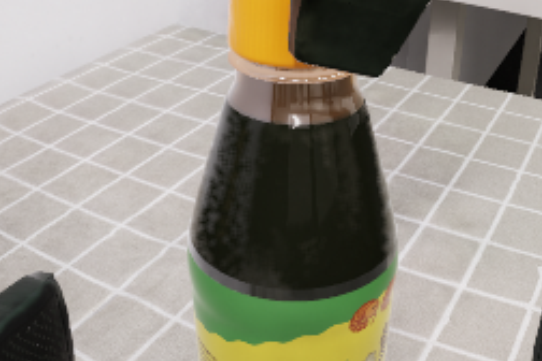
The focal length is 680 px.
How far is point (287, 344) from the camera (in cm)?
15.9
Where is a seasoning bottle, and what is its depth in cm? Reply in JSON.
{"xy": [308, 230], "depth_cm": 15.0}
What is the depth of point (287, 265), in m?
0.15
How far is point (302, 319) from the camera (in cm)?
15.5
